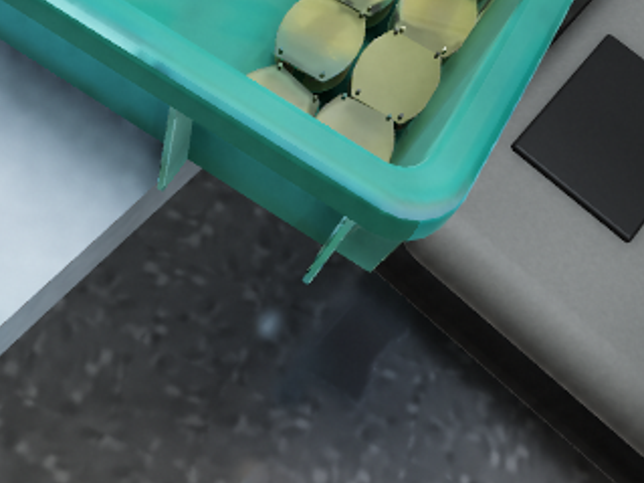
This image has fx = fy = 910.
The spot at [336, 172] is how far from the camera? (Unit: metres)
0.220 m.
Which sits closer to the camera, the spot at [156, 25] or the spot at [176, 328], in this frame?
The spot at [156, 25].
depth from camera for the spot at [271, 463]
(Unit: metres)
0.989 m.
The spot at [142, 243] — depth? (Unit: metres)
1.035 m.
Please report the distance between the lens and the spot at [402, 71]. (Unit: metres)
0.300 m.
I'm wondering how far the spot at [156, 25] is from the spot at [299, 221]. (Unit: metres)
0.088 m.
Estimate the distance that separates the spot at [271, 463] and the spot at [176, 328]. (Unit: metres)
0.176 m.
